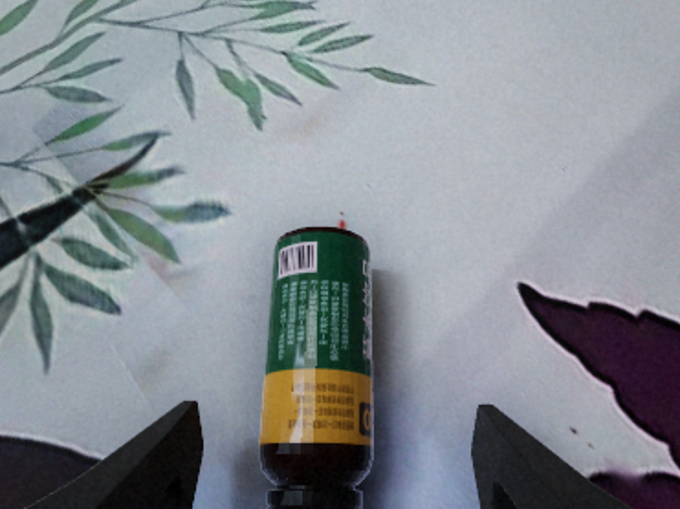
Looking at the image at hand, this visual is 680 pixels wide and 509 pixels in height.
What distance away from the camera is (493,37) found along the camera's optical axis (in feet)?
0.581

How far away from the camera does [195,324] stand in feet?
0.438

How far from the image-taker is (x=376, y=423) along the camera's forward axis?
122mm

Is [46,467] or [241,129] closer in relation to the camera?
[46,467]

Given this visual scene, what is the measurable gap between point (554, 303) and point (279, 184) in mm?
85

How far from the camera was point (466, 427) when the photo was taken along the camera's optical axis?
122 mm

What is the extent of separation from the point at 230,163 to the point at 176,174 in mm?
16

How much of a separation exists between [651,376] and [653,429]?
0.013m

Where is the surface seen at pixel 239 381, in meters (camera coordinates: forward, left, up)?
(0.127, 0.026, -0.032)

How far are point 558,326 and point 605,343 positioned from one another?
0.012 metres

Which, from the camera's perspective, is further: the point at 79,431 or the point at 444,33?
the point at 444,33

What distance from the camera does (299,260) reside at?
0.115 m

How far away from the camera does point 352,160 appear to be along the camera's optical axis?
0.509ft

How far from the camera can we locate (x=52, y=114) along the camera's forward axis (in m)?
0.164

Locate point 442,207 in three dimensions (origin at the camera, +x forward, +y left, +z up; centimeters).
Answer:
(14.8, -3.0, 1.4)

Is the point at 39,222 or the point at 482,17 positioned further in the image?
the point at 482,17

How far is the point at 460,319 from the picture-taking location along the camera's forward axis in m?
0.133

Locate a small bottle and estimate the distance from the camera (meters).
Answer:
(314, 270), 0.113 meters
